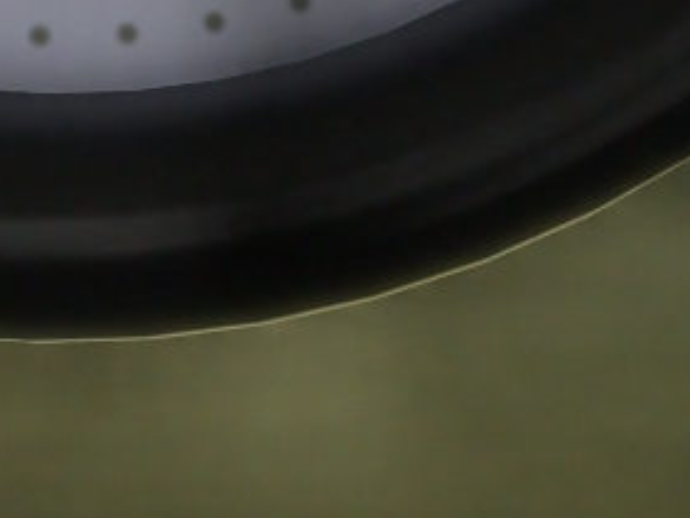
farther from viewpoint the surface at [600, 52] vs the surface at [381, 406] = surface at [381, 406]
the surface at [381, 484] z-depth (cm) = 9.1
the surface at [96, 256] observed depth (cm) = 5.0
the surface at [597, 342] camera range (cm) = 9.0
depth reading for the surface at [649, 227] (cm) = 8.9
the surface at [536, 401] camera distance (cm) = 9.0
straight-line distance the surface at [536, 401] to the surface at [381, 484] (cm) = 1.1
